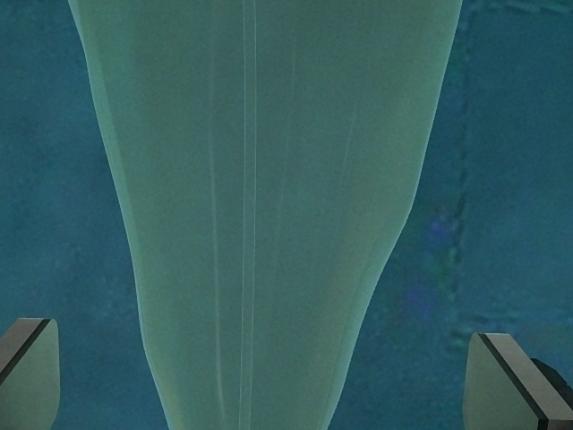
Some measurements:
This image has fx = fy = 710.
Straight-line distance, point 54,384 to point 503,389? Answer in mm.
88 mm
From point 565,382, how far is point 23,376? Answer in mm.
99 mm
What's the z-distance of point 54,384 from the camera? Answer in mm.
144 mm
